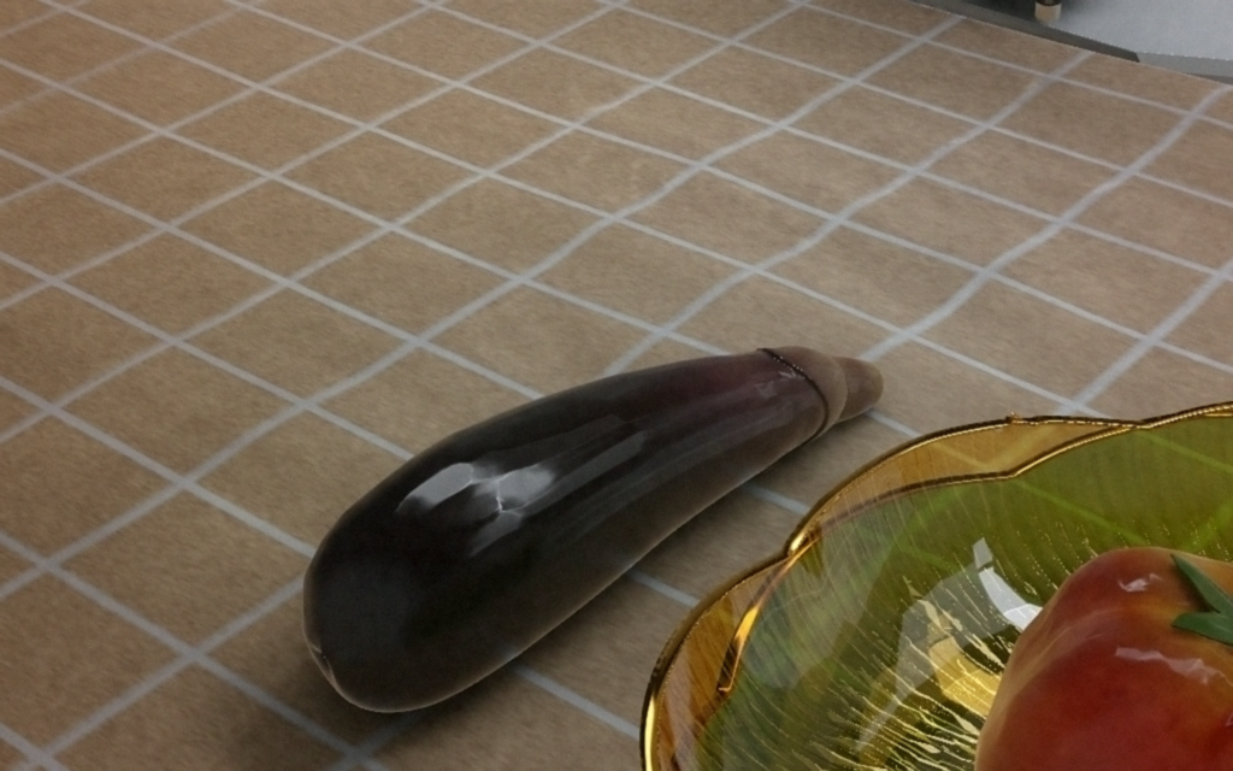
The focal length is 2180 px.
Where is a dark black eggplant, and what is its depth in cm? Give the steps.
Position in the image: (434, 539)
Opposite edges: (519, 404), (631, 565)
Size in the image = sqrt((631 - 519)**2 + (565 - 404)**2) = 196 px
Physical size ~ 4.1 cm
Depth = focal length * physical size / size in the image = 2180 * 4.1 / 196 = 45.6 cm
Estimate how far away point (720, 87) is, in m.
0.672
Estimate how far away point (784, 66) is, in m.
0.684
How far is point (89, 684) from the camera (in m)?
0.441
